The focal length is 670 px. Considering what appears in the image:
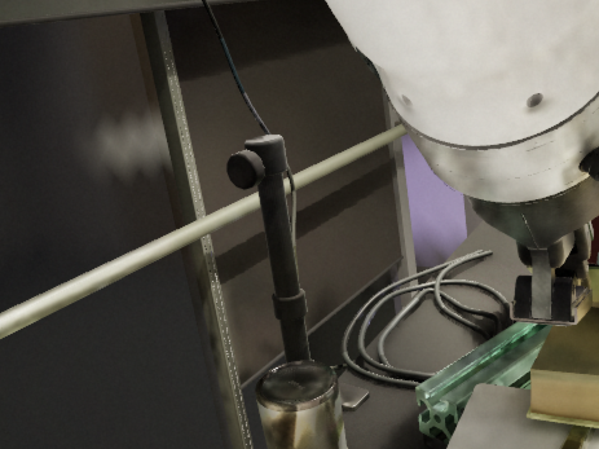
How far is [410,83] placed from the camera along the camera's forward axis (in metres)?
0.215

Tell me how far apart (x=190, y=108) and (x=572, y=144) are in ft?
4.272

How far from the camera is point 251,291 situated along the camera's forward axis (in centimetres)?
167.0

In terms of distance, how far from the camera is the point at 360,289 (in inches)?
82.76

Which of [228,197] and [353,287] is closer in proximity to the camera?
[228,197]

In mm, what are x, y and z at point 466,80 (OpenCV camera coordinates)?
(50, -43, 198)

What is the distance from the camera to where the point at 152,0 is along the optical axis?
120.6 cm

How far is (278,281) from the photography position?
0.558 meters

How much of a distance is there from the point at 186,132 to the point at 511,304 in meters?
1.183

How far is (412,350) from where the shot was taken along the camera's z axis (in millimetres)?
646

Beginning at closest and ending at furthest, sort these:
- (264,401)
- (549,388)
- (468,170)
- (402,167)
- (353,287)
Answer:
(468,170), (549,388), (264,401), (353,287), (402,167)

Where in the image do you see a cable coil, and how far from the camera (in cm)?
[406,280], 76.4 cm

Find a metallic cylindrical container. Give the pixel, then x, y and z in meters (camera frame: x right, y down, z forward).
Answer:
(298, 412), at (-0.001, 0.129, 0.463)

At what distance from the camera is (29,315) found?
1042 mm

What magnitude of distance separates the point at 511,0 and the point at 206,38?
140.3 cm

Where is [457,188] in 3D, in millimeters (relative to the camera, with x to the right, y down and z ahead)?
(65, -15, 275)

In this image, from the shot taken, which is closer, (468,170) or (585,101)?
(585,101)

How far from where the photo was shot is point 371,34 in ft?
0.626

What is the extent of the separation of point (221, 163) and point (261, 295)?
0.364 meters
